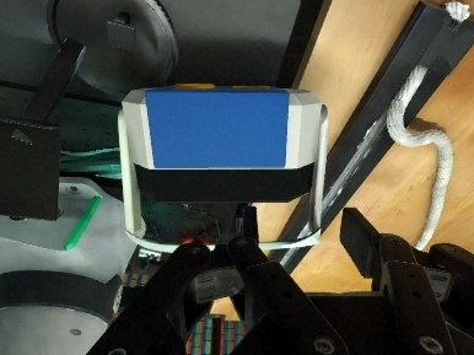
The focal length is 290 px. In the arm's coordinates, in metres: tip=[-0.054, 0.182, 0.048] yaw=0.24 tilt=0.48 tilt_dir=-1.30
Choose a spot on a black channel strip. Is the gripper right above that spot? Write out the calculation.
Black channel strip: pixel (346, 166)
Going straight down, the gripper lands at: (280, 109)
Error right in the image ≈ 0.123 m
Error up in the image ≈ -0.154 m
Image right, in the arm's axes = (cos(yaw), sin(yaw)) = (cos(0.24), sin(0.24)) = (0.971, 0.238)
Image up, in the arm's axes = (-sin(yaw), cos(yaw)) = (-0.238, 0.971)
Move = error right * image right + error up * image up = 0.123 * (0.971, 0.238) + (-0.154) * (-0.238, 0.971) = (0.156, -0.120) m
Goal = tip + move = (-0.054, 0.182) + (0.156, -0.120) = (0.102, 0.062) m
Distance to move = sqrt(0.156^2 + (-0.120)^2) = 0.197 m
Lined up (within 0.02 m)? 0.197 >= 0.02, so no
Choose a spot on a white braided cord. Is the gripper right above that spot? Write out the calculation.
White braided cord: pixel (398, 130)
Going straight down, the gripper lands at: (280, 109)
Error right in the image ≈ 0.150 m
Error up in the image ≈ -0.064 m
Image right, in the arm's axes = (cos(yaw), sin(yaw)) = (cos(0.24), sin(0.24)) = (0.971, 0.238)
Image up, in the arm's axes = (-sin(yaw), cos(yaw)) = (-0.238, 0.971)
Move = error right * image right + error up * image up = 0.150 * (0.971, 0.238) + (-0.064) * (-0.238, 0.971) = (0.161, -0.026) m
Goal = tip + move = (-0.054, 0.182) + (0.161, -0.026) = (0.107, 0.156) m
Distance to move = sqrt(0.161^2 + (-0.026)^2) = 0.163 m
Lined up (within 0.02 m)? 0.163 >= 0.02, so no
